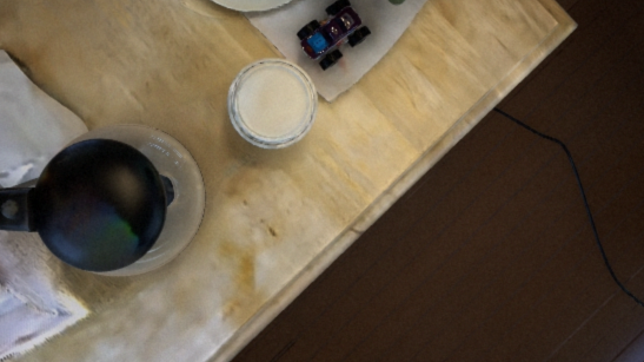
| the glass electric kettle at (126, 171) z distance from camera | 24.4 in |
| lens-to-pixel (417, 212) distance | 69.5 in |
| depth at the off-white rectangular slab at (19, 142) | 31.7 in |
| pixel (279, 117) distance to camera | 28.4 in |
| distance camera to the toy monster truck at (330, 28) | 31.1 in |
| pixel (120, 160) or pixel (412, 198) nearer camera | pixel (120, 160) |
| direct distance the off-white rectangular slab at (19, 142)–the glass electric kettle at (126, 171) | 10.0 in |
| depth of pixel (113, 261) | 24.6 in |
